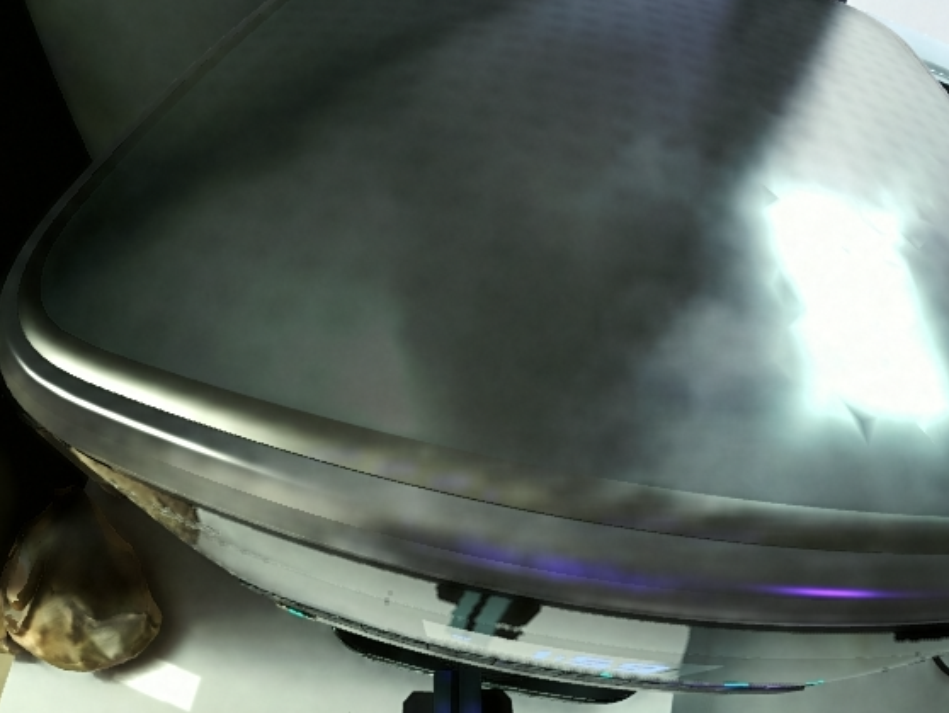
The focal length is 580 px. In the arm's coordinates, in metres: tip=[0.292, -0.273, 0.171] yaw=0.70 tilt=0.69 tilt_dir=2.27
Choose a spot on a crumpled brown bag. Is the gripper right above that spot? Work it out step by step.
Crumpled brown bag: at (60, 567)
Going straight down, the gripper lands at: (449, 695)
Offset right in the picture ≈ -0.265 m
Offset up in the picture ≈ 0.048 m
Picture right, in the arm's axes = (cos(yaw), sin(yaw)) = (cos(0.70), sin(0.70)) = (0.765, 0.644)
Picture up, in the arm's axes = (-sin(yaw), cos(yaw)) = (-0.644, 0.765)
Move = offset right × picture right + offset up × picture up = -0.265 × (0.765, 0.644) + 0.048 × (-0.644, 0.765) = (-0.234, -0.134) m
New position = tip + move = (0.292, -0.273) + (-0.234, -0.134) = (0.058, -0.407) m
Length of the move = √((-0.234)² + (-0.134)²) = 0.270 m
Lined up (within 0.02 m)? 0.270 ≥ 0.02, so no
